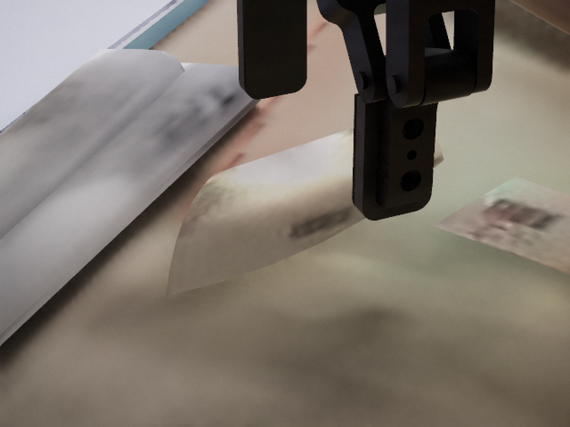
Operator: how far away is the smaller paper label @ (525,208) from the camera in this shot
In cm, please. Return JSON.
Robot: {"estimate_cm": 43.1}
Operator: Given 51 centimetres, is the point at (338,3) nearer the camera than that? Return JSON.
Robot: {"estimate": true}
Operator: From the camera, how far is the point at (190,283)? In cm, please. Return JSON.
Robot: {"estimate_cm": 38.7}
